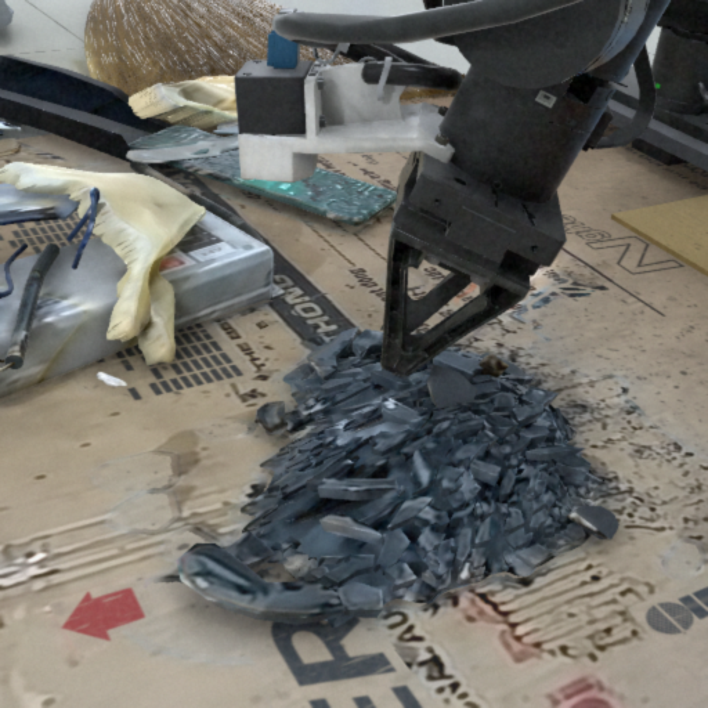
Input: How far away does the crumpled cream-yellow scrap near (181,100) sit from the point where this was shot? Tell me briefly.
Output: 83.0 cm.
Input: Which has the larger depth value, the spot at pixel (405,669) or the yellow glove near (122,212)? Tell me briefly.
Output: The yellow glove near (122,212), I'd say.
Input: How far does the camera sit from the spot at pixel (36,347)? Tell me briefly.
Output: Looks like 51.5 cm.
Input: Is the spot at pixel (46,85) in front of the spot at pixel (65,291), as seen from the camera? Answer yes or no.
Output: no
